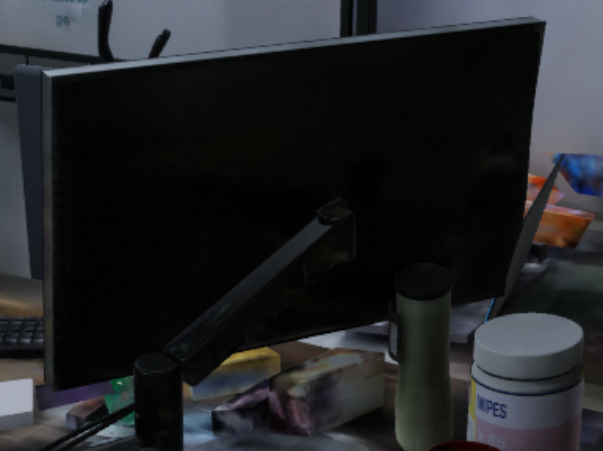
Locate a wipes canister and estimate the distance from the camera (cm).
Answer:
(520, 375), 144.0 cm

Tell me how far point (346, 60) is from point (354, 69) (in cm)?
1.4

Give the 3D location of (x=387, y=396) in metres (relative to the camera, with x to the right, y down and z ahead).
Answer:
(0.110, 0.219, 1.787)

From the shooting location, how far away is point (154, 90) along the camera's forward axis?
145.2 cm

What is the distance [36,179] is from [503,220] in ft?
4.328

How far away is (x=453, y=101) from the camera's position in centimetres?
163.7

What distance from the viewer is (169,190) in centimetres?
149.4

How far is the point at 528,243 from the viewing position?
91.00 inches

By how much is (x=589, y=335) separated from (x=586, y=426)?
55.3 cm

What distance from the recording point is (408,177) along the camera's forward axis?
5.365ft

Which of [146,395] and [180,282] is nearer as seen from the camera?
[146,395]

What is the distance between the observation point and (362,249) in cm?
164.3

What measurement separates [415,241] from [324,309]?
0.447 ft

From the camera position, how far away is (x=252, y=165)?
151.8 centimetres

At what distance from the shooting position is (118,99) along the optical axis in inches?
56.63

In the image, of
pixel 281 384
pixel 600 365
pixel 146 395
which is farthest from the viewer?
pixel 600 365

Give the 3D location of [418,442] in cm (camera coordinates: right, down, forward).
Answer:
(13.5, 25.0, 161.4)

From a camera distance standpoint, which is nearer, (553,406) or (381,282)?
(553,406)
